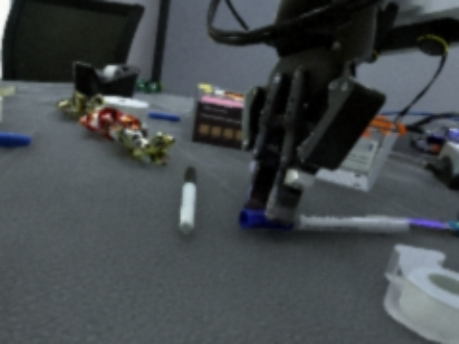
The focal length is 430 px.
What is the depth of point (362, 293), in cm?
26.5
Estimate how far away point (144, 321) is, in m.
0.20
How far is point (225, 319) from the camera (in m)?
0.21
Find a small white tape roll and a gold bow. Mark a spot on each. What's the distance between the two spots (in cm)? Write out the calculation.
Small white tape roll: pixel (454, 318), depth: about 21.7 cm
Gold bow: pixel (166, 141), depth: about 46.4 cm
Offset across the image: about 19.1 cm
Depth offset = 46.4 - 21.7 = 24.7 cm
Straight-line distance = sqrt(offset across the image^2 + depth offset^2) = sqrt(19.1^2 + 24.7^2) = 31.2 cm
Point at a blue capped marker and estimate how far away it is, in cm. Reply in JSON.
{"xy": [394, 229], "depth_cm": 36.9}
